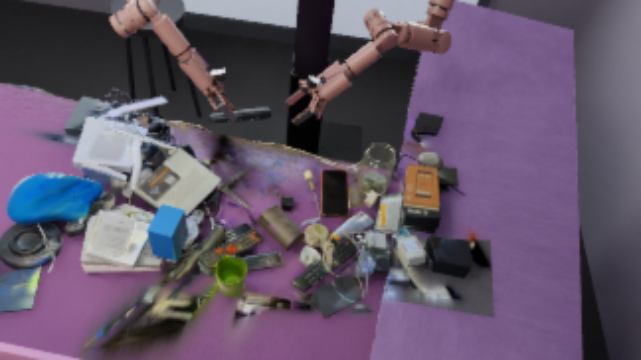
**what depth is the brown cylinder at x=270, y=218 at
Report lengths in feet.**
5.0

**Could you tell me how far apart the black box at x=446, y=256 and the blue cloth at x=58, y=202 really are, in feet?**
3.2

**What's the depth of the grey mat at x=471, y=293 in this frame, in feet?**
4.7

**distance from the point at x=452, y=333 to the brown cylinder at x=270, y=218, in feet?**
1.8

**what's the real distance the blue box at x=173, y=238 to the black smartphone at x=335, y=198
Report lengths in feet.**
1.6

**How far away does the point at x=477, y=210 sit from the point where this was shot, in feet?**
5.3

